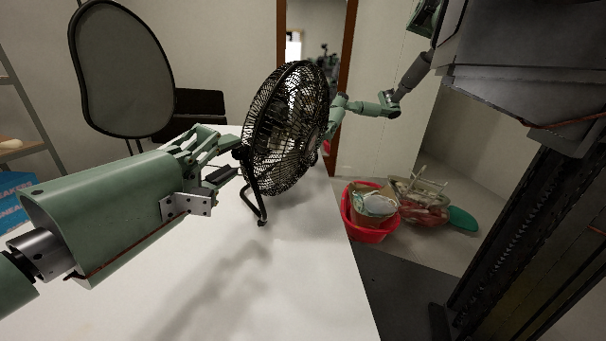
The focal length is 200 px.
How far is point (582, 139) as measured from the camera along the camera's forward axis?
1.023 feet

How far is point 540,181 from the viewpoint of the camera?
1.457ft

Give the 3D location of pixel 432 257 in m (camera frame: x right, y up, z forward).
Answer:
(0.891, -0.597, 1.387)

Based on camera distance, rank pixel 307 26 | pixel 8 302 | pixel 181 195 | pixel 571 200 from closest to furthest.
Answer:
pixel 8 302
pixel 181 195
pixel 571 200
pixel 307 26

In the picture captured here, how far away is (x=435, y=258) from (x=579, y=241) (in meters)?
1.163

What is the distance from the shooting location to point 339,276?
31.7 centimetres

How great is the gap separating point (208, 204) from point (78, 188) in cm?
9.6

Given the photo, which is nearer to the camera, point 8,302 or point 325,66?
point 8,302

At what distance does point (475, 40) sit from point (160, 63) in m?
1.739

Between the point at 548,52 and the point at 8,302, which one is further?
the point at 548,52

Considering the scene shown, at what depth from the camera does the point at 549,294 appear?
1.449ft

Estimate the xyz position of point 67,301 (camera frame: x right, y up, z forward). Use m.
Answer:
(-0.307, -0.171, 0.263)

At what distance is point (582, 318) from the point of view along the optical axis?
3.509 ft

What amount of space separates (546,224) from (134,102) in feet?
5.998

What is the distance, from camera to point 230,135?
0.299 metres

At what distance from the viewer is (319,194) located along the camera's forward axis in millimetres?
526

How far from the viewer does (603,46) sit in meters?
0.231
